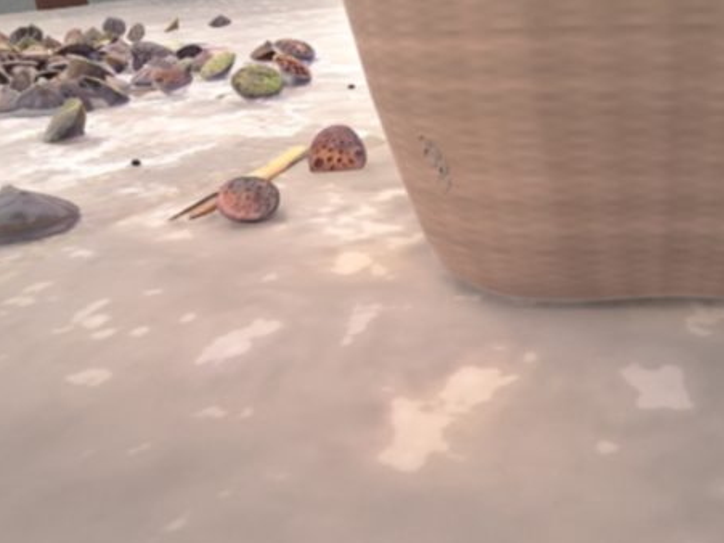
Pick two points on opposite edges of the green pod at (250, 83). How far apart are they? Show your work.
True size ≈ 11.2 cm
Edges: (231, 83), (284, 83)
Apparent size = 284 − 231 = 53 px
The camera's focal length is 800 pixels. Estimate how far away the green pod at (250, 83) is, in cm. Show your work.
Distance = focal length × true size / apparent size = 800 × 11.2 / 53 = 169.1 cm
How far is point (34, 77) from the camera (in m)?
1.992
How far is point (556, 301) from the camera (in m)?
0.697
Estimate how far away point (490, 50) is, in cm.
57.4
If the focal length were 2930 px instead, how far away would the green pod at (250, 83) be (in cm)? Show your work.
Distance = focal length × true size / apparent size = 2930 × 11.2 / 53 = 619.2 cm
